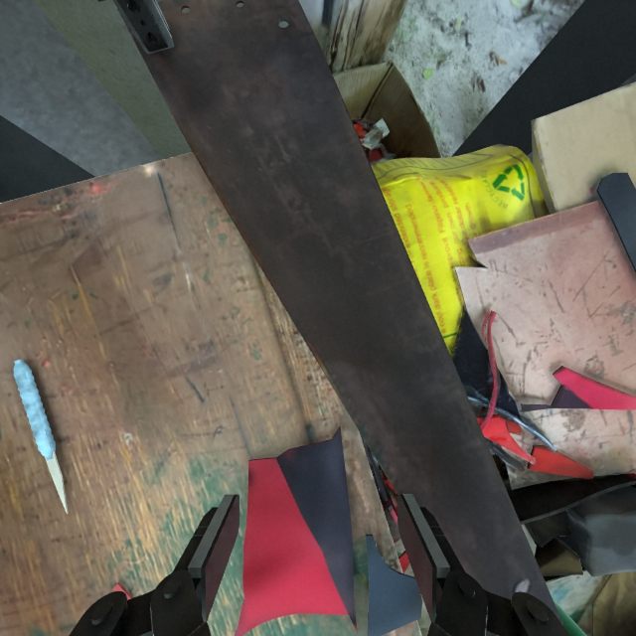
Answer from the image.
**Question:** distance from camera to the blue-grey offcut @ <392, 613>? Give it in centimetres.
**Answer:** around 16.5 centimetres

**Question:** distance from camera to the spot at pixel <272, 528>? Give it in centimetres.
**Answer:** around 16.4 centimetres

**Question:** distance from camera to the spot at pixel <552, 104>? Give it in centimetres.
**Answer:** around 40.8 centimetres

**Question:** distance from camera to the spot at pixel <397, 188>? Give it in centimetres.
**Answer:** around 20.1 centimetres

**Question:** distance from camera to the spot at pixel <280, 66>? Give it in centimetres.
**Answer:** around 16.7 centimetres

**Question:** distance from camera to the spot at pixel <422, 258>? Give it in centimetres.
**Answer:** around 19.3 centimetres

